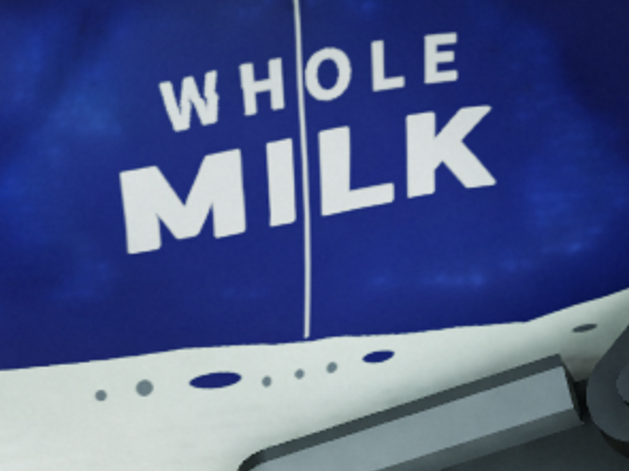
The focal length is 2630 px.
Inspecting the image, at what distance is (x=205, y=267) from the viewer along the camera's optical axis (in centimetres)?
25.6

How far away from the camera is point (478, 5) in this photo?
0.247 metres

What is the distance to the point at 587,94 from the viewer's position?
253 millimetres

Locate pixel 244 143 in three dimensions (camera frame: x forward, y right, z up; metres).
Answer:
(0.249, -0.007, 0.009)

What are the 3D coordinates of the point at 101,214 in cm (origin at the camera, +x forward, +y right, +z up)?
(24.9, -2.0, 0.2)

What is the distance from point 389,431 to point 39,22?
0.063 metres

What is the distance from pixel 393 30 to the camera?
0.247 meters

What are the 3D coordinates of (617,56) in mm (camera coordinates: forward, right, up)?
(248, 29, 17)

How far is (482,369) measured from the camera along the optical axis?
0.903 ft

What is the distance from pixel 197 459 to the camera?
278 millimetres

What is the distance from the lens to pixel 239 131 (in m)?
0.248

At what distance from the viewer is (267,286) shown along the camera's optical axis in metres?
0.260

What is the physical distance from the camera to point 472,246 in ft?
0.865
